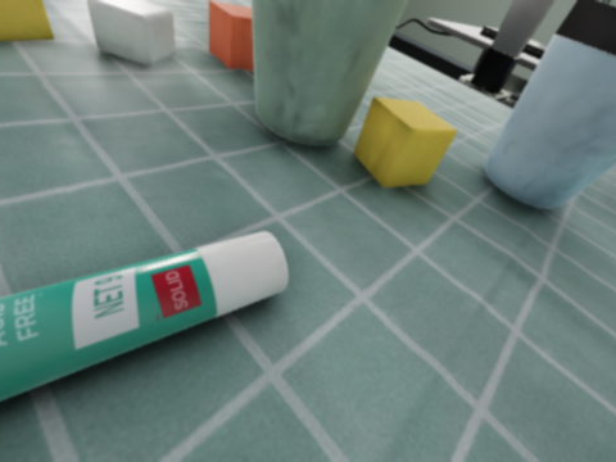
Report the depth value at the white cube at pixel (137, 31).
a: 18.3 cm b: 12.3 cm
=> a
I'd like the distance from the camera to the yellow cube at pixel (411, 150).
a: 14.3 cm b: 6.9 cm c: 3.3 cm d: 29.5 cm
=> a
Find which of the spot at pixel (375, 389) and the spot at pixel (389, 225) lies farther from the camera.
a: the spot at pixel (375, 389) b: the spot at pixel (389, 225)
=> b
